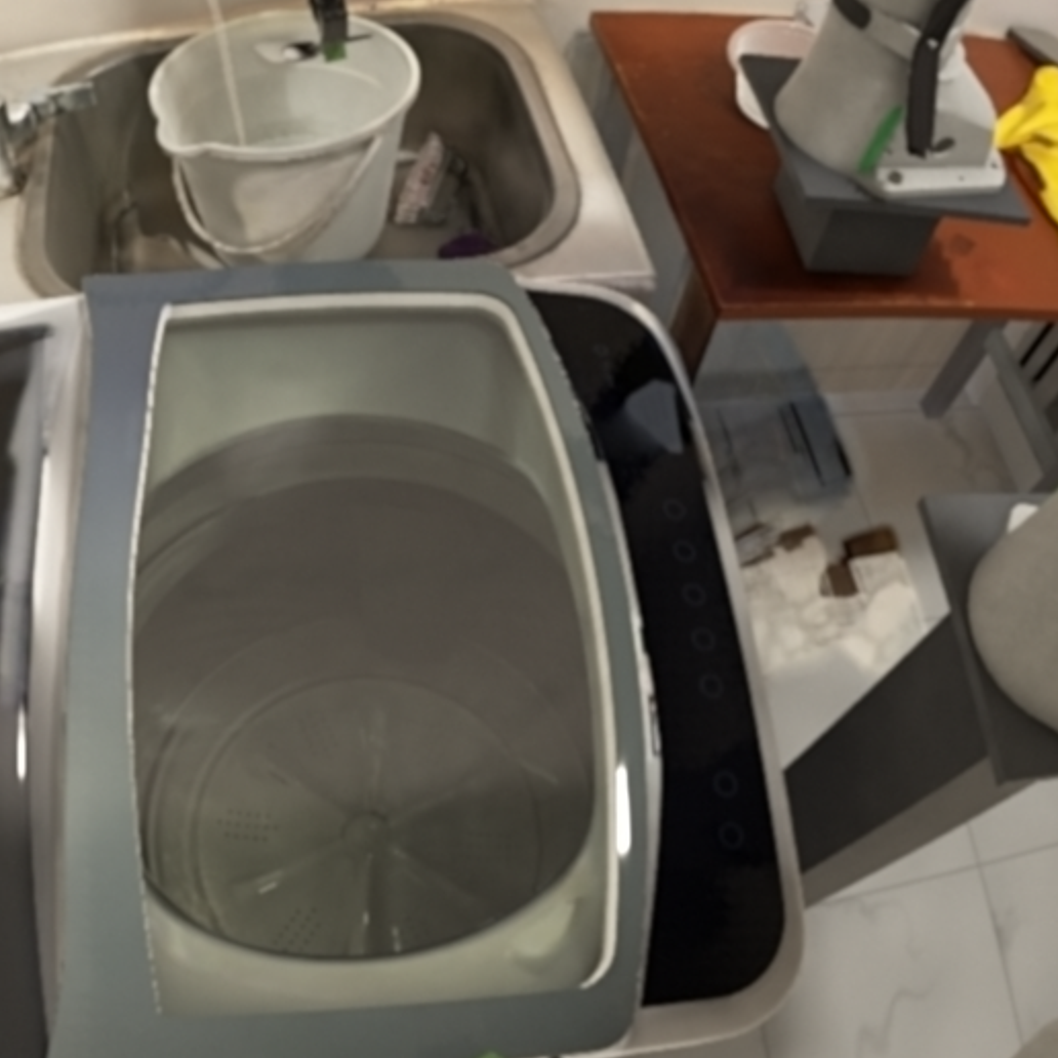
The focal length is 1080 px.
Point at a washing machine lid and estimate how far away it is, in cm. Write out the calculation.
Position in the image: (240, 845)
Edges: (65, 673), (639, 673)
Apparent size = 639 − 65 = 574 px
True size ≈ 36.3 cm
Distance = focal length × true size / apparent size = 1080 × 36.3 / 574 = 68.3 cm
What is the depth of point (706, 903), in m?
0.655
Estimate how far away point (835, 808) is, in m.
0.989
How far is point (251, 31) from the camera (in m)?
1.051
